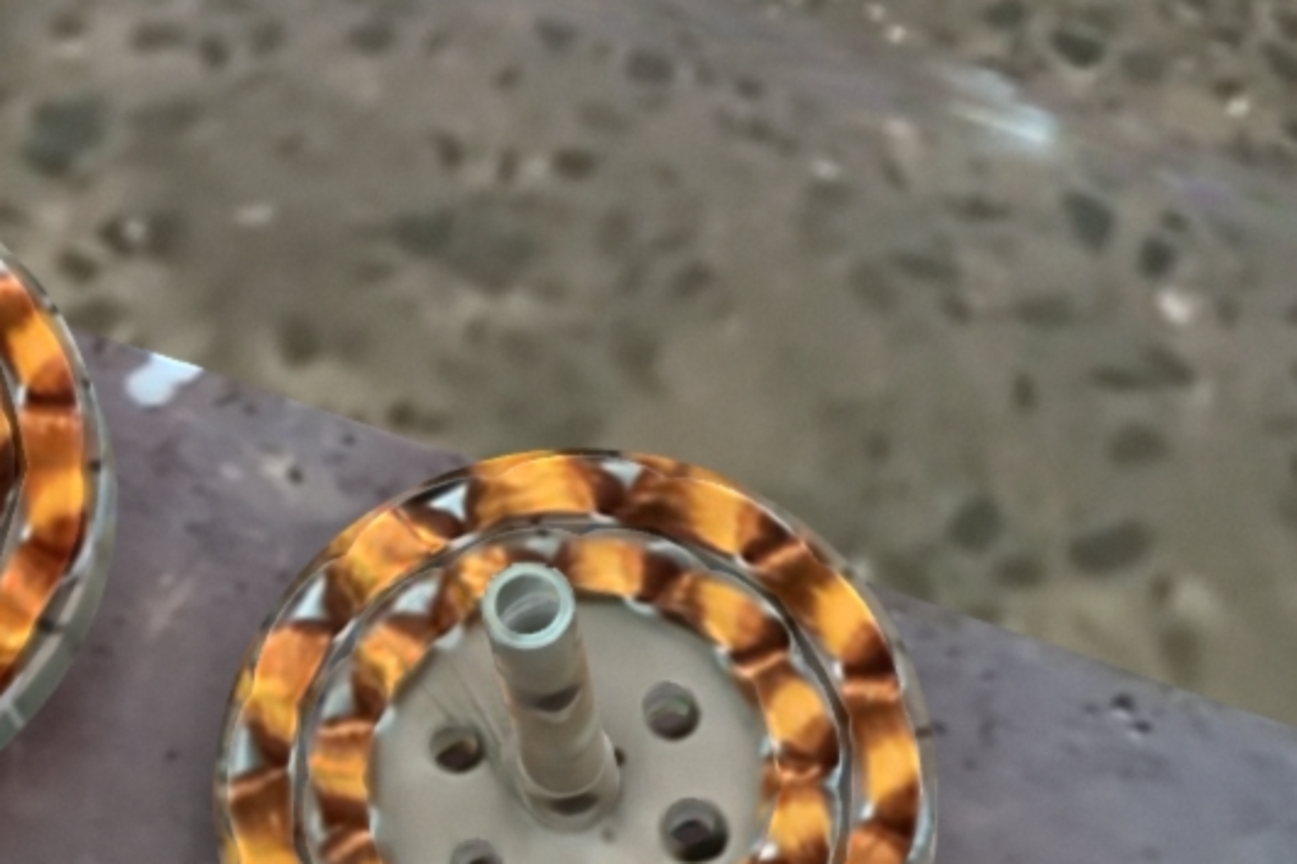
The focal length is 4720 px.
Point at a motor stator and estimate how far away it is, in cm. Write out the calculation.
Location: (346, 725)
Endpoints: (213, 804), (937, 804)
Span in pixels = 937 - 213 = 724 px
Actual span: about 12.4 cm
Depth = focal length * actual span / span in pixels = 4720 * 12.4 / 724 = 80.8 cm
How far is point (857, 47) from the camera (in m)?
2.20
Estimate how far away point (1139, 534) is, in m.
2.04
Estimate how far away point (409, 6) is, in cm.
221.3
